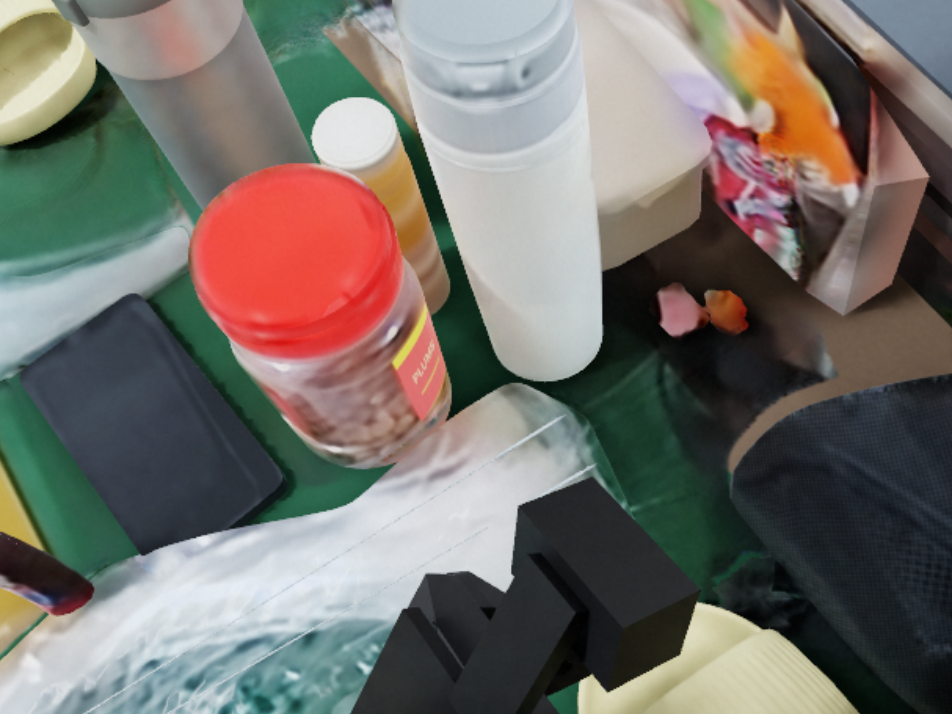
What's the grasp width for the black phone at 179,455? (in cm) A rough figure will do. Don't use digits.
eight centimetres
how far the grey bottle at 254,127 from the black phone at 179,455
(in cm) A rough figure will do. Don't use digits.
seventeen centimetres
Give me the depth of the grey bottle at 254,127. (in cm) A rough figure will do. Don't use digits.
forty-five centimetres
